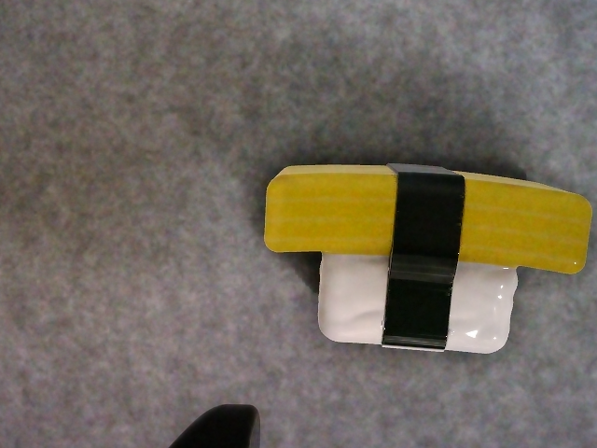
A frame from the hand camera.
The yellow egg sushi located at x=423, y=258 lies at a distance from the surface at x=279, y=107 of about 3.9 centimeters.
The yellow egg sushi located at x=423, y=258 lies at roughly 8.3 centimeters from the camera.
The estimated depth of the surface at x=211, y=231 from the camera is 10.8 centimeters.
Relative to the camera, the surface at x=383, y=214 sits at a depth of 8.3 centimeters.
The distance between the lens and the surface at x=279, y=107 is 10.8 centimeters.
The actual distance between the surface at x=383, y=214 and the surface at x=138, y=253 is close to 4.6 centimeters.
